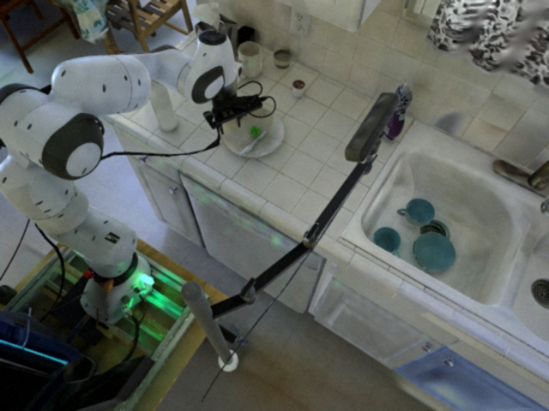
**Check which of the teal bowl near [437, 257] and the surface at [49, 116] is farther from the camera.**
the teal bowl near [437, 257]

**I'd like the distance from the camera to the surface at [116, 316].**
1.21 metres

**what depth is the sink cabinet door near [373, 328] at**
1.55 metres

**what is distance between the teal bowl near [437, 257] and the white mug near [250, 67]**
0.95 metres

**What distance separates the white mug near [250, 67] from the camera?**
1.50 metres

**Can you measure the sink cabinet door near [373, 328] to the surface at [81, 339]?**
1.01 metres

